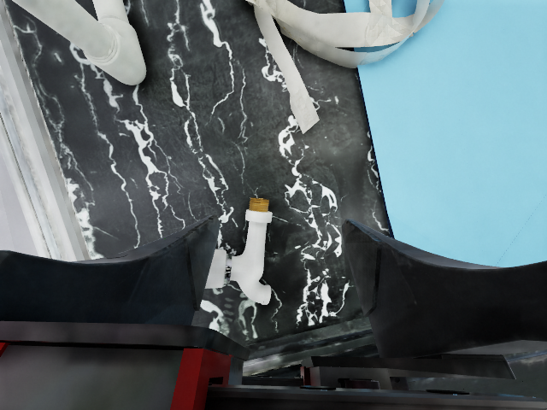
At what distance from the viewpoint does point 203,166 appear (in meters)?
0.24

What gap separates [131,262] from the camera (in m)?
0.07

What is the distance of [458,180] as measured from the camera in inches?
8.69

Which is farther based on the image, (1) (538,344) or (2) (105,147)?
(2) (105,147)

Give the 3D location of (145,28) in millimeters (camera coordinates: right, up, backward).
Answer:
(-134, 185, -226)

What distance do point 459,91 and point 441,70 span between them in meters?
0.03

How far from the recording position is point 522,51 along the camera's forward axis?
20.9 cm

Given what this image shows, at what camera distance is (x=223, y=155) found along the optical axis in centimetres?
23.4

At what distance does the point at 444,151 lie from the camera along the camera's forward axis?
219 millimetres

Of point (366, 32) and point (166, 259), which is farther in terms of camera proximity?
point (366, 32)

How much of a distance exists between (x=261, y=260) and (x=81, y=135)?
0.788ft

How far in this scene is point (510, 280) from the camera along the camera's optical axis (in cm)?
4.6

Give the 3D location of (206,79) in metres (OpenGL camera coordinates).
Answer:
(-0.071, 0.132, -0.228)

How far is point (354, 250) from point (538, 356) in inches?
11.99

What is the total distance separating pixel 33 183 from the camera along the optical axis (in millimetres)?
255

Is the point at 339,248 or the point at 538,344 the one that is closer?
the point at 538,344

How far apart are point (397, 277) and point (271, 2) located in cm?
27.3
